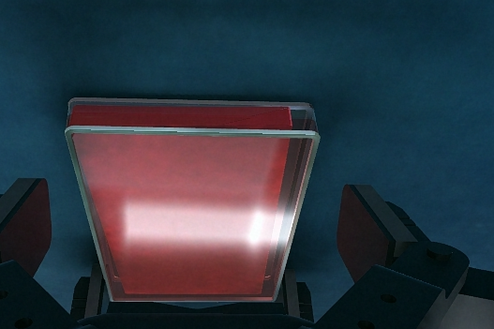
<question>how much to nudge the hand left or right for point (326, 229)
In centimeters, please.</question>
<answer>5 right</answer>
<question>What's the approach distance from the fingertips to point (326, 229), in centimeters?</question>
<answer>5</answer>
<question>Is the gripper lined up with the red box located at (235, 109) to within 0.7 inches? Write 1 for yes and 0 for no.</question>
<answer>0</answer>
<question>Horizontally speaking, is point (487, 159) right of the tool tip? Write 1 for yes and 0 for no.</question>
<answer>1</answer>
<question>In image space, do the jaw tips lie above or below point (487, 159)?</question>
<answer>below</answer>
